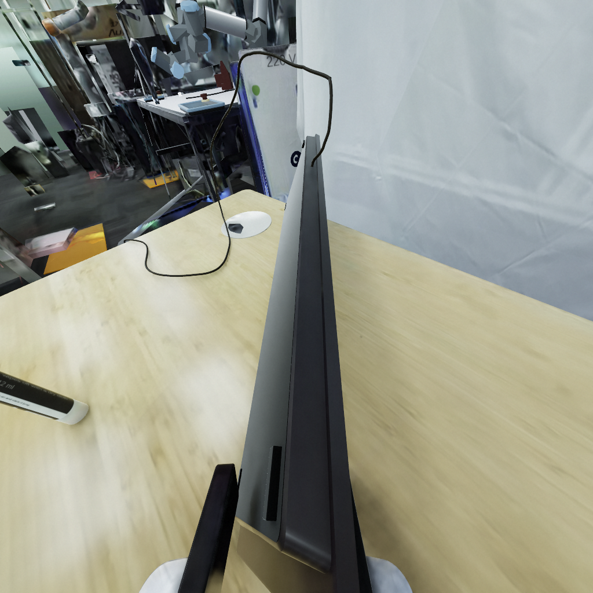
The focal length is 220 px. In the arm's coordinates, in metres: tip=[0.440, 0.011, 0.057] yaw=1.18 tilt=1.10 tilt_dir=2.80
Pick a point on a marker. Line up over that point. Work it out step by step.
Marker: at (18, 394)
Spot straight below the gripper: (286, 477)
Gap right in the image ≈ -0.199 m
Gap up in the image ≈ 0.049 m
Image right, in the arm's axes = (cos(yaw), sin(yaw)) = (cos(1.18), sin(1.18)) = (0.381, 0.925)
Image up, in the arm's axes = (-sin(yaw), cos(yaw)) = (-0.925, 0.381)
Move = gap right · image right + gap up · image up = -0.199 · (0.381, 0.925) + 0.049 · (-0.925, 0.381) = (-0.121, -0.165) m
Target = tip + move = (0.440, 0.011) + (-0.121, -0.165) = (0.319, -0.154) m
Length of the move = √((-0.121)² + (-0.165)²) = 0.205 m
Lined up already (within 0.02 m)? 0.205 ≥ 0.02, so no
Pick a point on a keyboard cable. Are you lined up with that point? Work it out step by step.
Keyboard cable: at (319, 73)
Spot straight below the gripper: (286, 477)
Gap right in the image ≈ 0.038 m
Gap up in the image ≈ 0.280 m
Image right, in the arm's axes = (cos(yaw), sin(yaw)) = (cos(1.18), sin(1.18)) = (0.381, 0.925)
Image up, in the arm's axes = (-sin(yaw), cos(yaw)) = (-0.925, 0.381)
Move = gap right · image right + gap up · image up = 0.038 · (0.381, 0.925) + 0.280 · (-0.925, 0.381) = (-0.245, 0.142) m
Target = tip + move = (0.440, 0.011) + (-0.245, 0.142) = (0.195, 0.153) m
Length of the move = √((-0.245)² + 0.142²) = 0.283 m
Lined up (within 0.02 m)? 0.283 ≥ 0.02, so no
